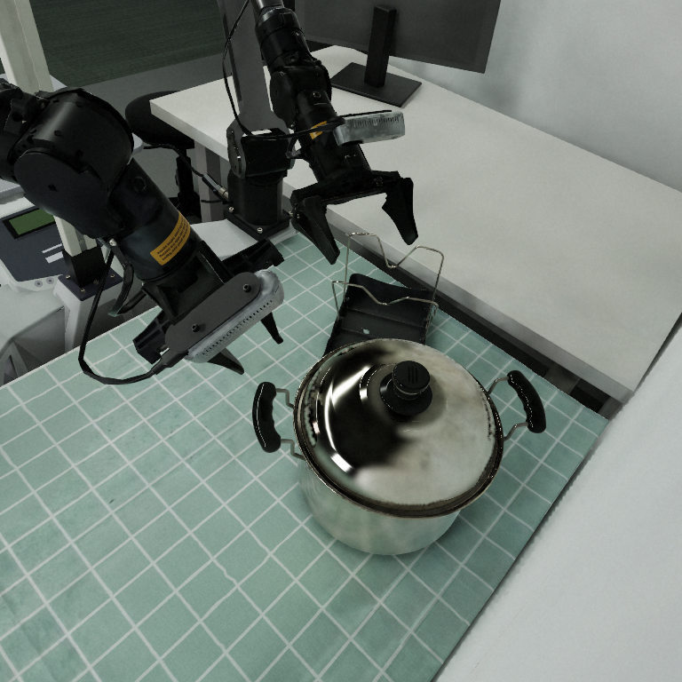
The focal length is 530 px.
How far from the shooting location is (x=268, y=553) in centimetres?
57.8

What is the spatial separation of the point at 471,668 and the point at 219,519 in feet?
1.06

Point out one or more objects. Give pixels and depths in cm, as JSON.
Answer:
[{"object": "silver pot lid", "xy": [398, 434], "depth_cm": 50.3}, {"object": "black rack", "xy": [403, 320], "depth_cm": 84.3}]

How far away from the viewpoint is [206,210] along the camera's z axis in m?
1.46

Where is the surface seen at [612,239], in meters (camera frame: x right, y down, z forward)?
(0.553, -0.207, 1.078)

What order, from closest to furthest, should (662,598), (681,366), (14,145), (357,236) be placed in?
(662,598) < (14,145) < (681,366) < (357,236)

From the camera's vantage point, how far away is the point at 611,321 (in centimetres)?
90.5

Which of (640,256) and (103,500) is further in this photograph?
(640,256)

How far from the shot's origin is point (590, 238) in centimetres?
107.1

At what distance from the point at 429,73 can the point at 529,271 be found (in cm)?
92.6

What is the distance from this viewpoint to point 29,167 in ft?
1.03

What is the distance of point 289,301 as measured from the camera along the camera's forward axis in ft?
2.78

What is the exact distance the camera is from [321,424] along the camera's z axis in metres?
0.52

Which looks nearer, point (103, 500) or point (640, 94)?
point (103, 500)

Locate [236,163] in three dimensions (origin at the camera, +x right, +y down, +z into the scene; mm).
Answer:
(-163, -277, 828)

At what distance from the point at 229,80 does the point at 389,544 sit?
1263 mm

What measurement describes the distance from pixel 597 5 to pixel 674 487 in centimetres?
138.6

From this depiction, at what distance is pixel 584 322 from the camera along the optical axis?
896 mm
